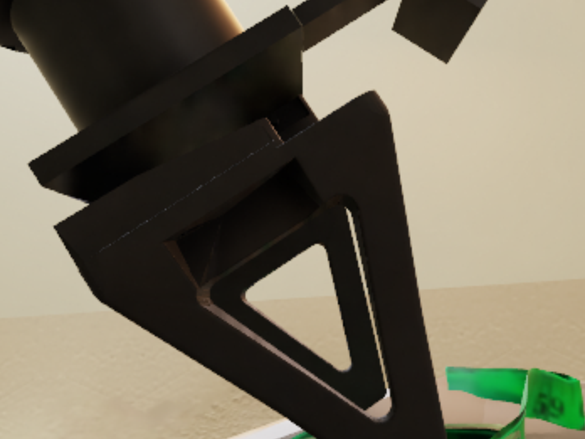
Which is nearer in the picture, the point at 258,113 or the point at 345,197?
the point at 345,197

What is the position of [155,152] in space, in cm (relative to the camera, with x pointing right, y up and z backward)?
(-3.4, 1.7, -15.6)

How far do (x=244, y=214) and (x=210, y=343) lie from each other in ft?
0.09

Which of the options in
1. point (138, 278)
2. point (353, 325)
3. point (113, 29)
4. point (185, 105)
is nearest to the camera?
point (138, 278)

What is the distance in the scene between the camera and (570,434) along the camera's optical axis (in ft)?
0.79

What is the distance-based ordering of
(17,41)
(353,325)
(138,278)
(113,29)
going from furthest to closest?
(353,325) → (17,41) → (113,29) → (138,278)

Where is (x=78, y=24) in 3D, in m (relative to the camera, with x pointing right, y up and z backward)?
(-0.054, 0.050, -0.163)

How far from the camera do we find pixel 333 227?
0.23 m

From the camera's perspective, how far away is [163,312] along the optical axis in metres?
0.12

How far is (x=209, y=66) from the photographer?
13.6 centimetres

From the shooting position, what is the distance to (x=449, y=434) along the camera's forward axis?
18.8 centimetres

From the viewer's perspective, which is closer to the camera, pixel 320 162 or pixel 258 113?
pixel 320 162

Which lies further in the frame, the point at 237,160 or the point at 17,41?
the point at 17,41

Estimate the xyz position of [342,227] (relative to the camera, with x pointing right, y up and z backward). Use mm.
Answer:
(18, -3, -228)

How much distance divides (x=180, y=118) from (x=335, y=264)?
0.324 ft

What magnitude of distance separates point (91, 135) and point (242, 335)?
5.3cm

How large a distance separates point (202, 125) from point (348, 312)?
9.6 cm

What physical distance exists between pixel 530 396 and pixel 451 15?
5.19 inches

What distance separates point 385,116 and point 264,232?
0.03 m

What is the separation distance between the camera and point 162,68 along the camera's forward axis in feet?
0.52

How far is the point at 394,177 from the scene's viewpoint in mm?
123

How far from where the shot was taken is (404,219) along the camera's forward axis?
12.5 cm

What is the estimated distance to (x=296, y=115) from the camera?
184 millimetres
